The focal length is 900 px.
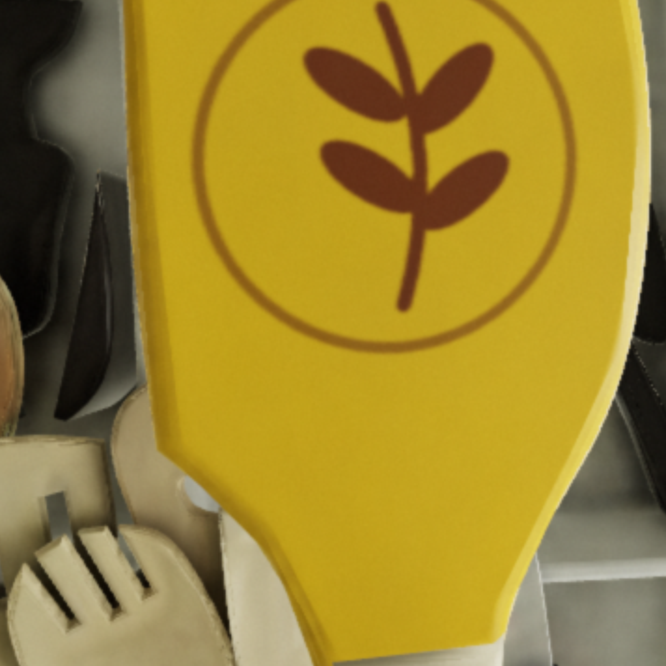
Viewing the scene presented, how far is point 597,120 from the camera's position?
0.332ft

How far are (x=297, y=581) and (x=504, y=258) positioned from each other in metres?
0.044

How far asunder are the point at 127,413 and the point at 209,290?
17.8 cm

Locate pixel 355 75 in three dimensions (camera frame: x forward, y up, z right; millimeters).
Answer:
(99, 29, 3)

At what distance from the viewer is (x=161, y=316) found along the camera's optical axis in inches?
3.97

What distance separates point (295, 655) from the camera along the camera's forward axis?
284mm

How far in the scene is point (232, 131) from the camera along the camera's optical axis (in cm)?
9.8

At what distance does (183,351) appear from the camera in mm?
101

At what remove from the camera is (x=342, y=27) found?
0.098 metres

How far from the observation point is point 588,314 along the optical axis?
0.104 metres

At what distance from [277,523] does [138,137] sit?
0.150ft

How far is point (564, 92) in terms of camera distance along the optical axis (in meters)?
0.100

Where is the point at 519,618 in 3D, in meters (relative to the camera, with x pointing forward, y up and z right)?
(0.280, -0.087, 0.058)
